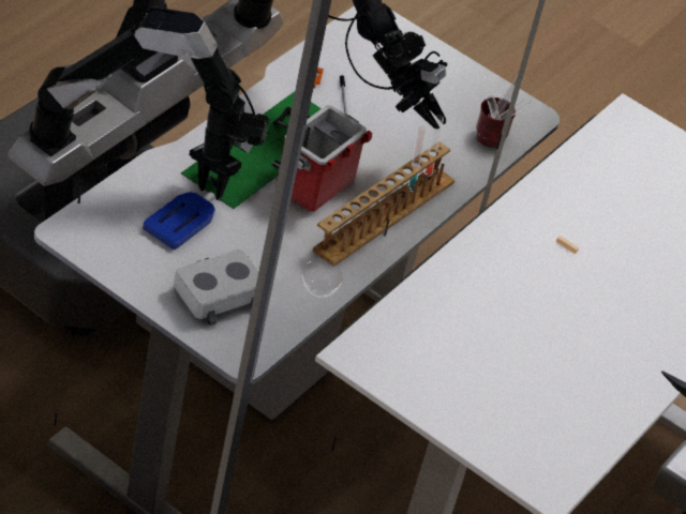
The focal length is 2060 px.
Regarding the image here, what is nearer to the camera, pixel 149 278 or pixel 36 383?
pixel 149 278

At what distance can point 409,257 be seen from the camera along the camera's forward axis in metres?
5.220

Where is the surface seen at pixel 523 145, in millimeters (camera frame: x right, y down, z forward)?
(415, -257, 4737)

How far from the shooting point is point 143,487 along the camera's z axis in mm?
4699

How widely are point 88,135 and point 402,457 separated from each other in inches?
44.50

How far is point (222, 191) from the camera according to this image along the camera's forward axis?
4393 mm

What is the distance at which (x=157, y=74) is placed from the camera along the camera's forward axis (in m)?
4.664

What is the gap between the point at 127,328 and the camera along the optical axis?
5160mm

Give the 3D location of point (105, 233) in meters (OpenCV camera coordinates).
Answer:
(-0.497, -0.048, 4.319)

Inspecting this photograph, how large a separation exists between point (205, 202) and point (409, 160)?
1.681ft

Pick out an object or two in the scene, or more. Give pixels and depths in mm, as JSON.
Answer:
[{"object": "liner", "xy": [325, 139], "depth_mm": 4548}, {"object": "lid", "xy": [217, 274], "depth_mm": 4211}, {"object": "wooden test tube rack", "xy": [343, 243], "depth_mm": 4363}, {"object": "clear glass container", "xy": [318, 272], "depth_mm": 4323}, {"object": "blue slotted slab", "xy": [178, 214], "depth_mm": 4365}, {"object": "red container", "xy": [310, 180], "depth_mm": 4411}]

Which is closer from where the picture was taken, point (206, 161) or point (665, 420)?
point (206, 161)

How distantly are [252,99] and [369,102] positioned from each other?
27.3 centimetres

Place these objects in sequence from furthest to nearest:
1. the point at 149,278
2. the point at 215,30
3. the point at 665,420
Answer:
the point at 665,420
the point at 215,30
the point at 149,278

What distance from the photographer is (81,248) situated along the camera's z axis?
4278 mm

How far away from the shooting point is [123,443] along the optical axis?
16.085 ft

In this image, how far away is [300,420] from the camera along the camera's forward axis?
504.4 centimetres

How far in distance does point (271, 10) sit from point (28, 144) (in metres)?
0.757
